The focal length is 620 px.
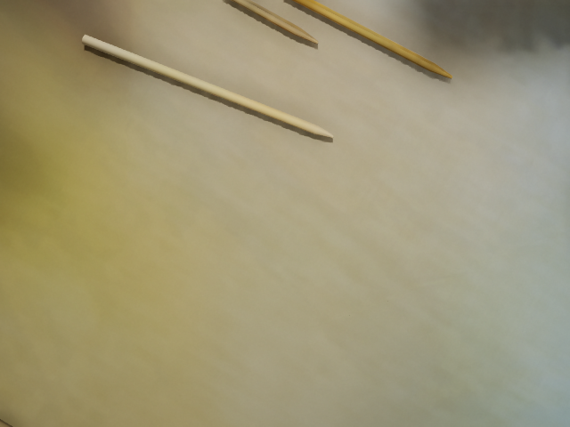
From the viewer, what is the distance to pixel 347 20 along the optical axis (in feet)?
0.857

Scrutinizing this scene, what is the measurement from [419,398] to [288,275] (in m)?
0.078

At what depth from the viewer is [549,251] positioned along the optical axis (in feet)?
0.893

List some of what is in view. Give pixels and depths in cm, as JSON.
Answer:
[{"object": "short skewer", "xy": [362, 33], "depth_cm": 26.2}]

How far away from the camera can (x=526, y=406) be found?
0.270 metres

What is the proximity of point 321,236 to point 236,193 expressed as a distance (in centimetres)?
4.1

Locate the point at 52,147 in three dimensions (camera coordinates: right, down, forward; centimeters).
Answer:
(-9.5, -2.7, 25.3)

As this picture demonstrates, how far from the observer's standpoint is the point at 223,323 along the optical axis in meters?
0.258

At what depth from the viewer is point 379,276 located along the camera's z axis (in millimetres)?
265

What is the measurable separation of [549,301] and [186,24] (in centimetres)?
19.8

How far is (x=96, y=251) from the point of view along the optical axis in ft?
0.834

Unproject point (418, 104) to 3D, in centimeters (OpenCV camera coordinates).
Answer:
(5.8, -4.7, 26.8)

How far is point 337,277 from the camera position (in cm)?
26.3

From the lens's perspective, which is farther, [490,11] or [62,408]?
[490,11]

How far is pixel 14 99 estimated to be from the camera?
252 millimetres

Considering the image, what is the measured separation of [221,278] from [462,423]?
12.2cm
